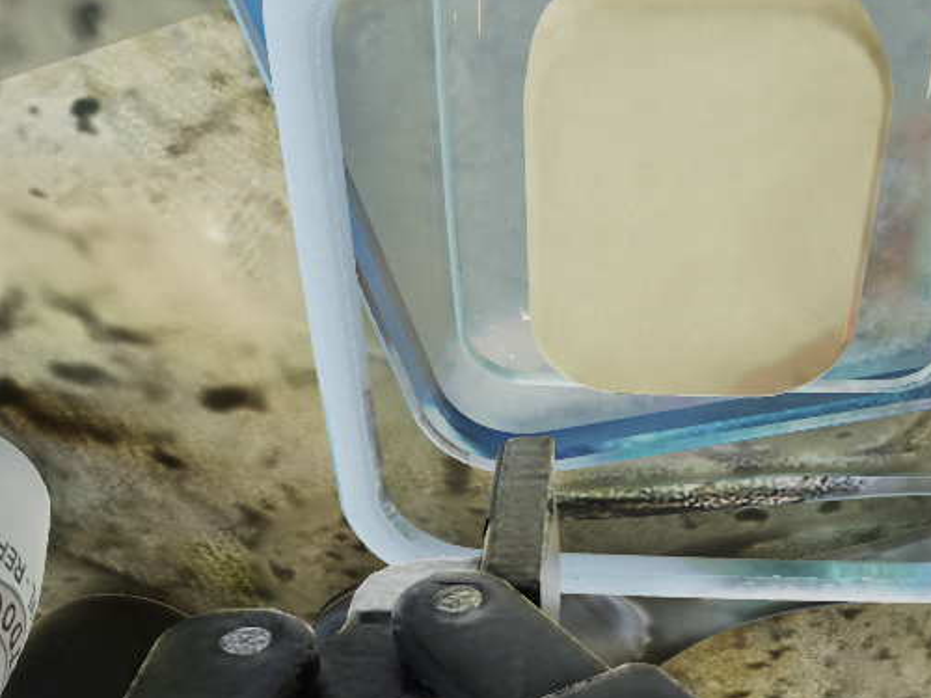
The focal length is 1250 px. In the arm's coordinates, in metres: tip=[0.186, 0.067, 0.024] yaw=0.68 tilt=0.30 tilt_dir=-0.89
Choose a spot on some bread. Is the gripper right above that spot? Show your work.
Bread: pixel (634, 179)
Spot straight below the gripper: (791, 166)
Error right in the picture ≈ -0.030 m
Error up in the picture ≈ -0.003 m
Picture right, in the arm's axes = (cos(yaw), sin(yaw)) = (cos(0.68), sin(0.68)) = (0.778, 0.629)
Picture up, in the arm's axes = (-sin(yaw), cos(yaw)) = (-0.629, 0.778)
Move = error right × picture right + error up × picture up = -0.030 × (0.778, 0.629) + (-0.003) × (-0.629, 0.778) = (-0.021, -0.021) m
New position = tip + move = (0.186, 0.067) + (-0.021, -0.021) = (0.165, 0.046) m
Length of the move = √((-0.021)² + (-0.021)²) = 0.030 m
Lined up (within 0.02 m)? 0.030 ≥ 0.02, so no
